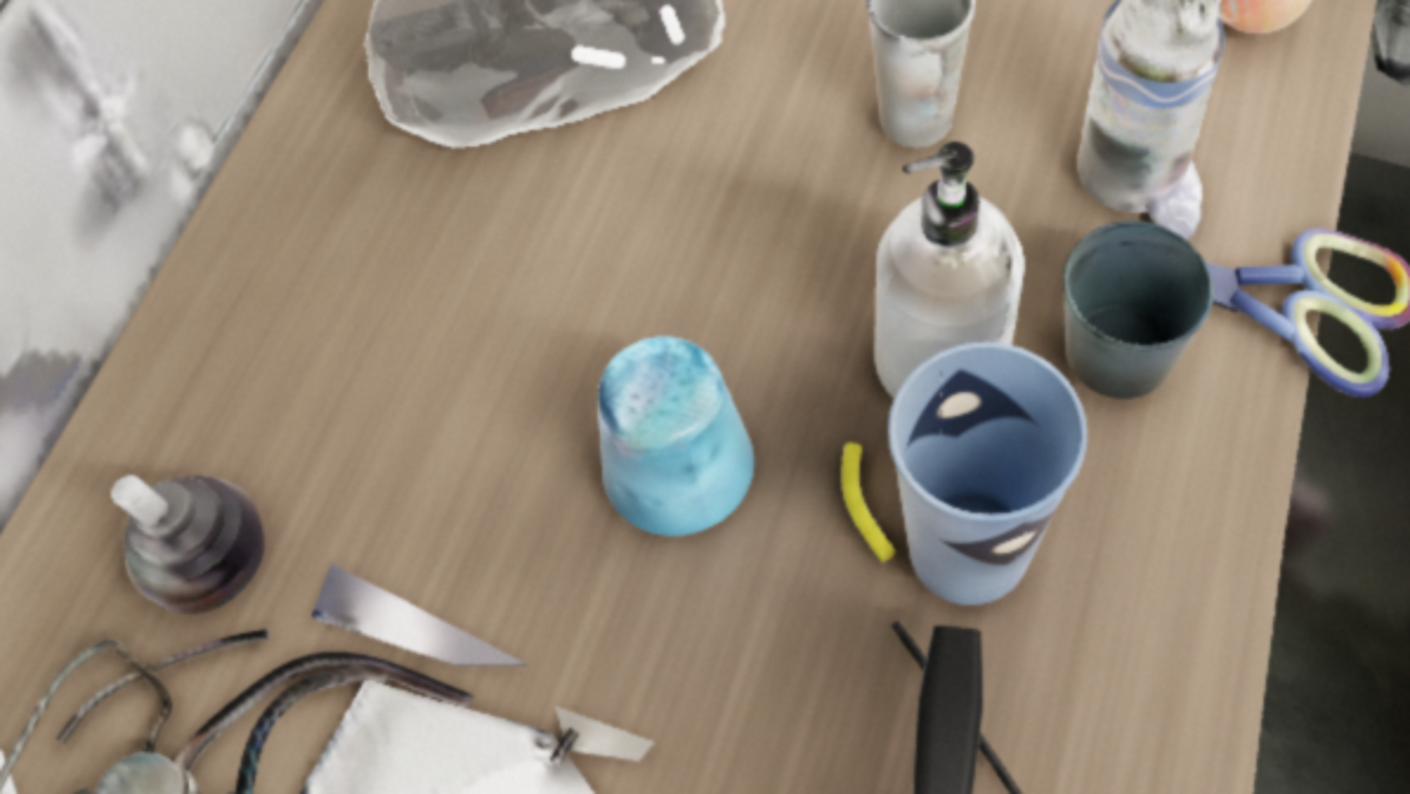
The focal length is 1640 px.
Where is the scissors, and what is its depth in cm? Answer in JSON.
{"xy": [1304, 249], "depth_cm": 90.7}
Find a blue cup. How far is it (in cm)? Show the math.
Location: (664, 414)
Endpoints: (600, 441), (745, 431)
Span in the image = √((745 − 600)² + (441 − 431)²) = 145 px
Physical span ≈ 7.4 cm
Distance = focal length × physical span / span in the image = 1640 × 7.4 / 145 = 83.7 cm
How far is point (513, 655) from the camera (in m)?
0.789
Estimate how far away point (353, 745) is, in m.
0.759
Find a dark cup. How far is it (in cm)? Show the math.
Location: (1137, 306)
Endpoints: (1138, 222), (1138, 397)
Span in the image = 397 − 222 = 175 px
Physical span ≈ 9.2 cm
Distance = focal length × physical span / span in the image = 1640 × 9.2 / 175 = 86.2 cm
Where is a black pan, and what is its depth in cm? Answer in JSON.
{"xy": [943, 724], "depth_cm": 70.5}
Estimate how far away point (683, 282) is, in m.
0.900
